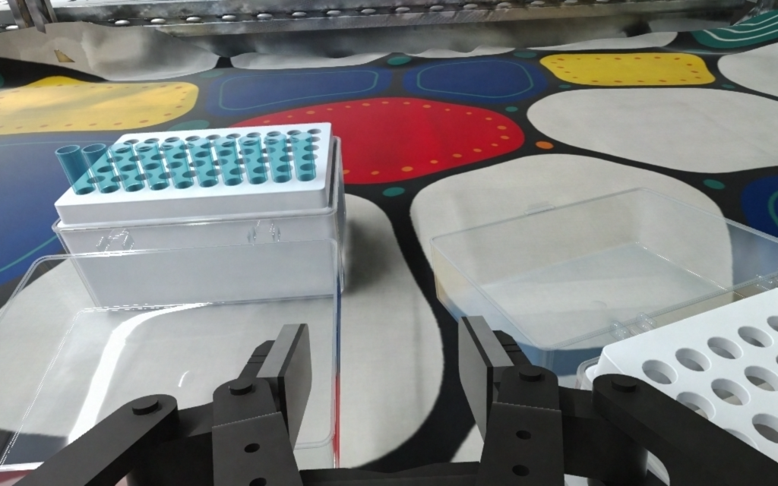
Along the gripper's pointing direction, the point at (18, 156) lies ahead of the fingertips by 11 in.
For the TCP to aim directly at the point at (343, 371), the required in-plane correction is 1 in left and 1 in down.
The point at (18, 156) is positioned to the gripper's left.
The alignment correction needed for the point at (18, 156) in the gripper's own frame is 11 in left and 2 in up.
